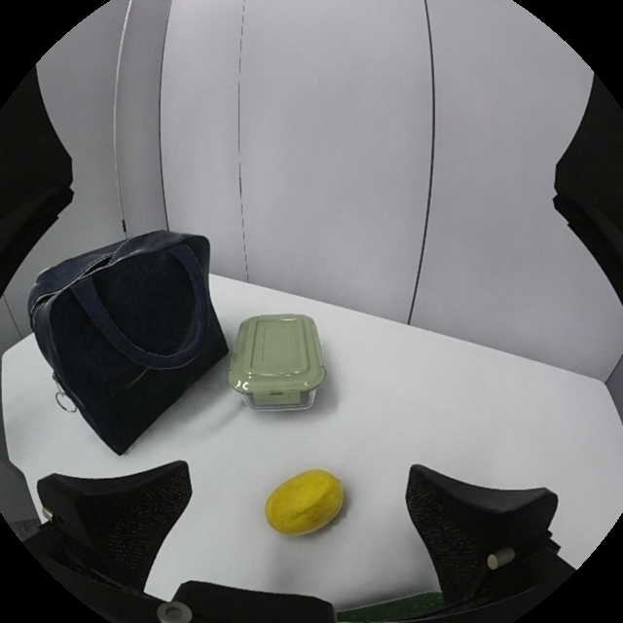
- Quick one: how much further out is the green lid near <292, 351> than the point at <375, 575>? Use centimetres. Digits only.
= 16.1
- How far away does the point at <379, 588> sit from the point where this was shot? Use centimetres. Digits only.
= 10.8
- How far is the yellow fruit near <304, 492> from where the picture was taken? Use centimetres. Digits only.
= 15.5
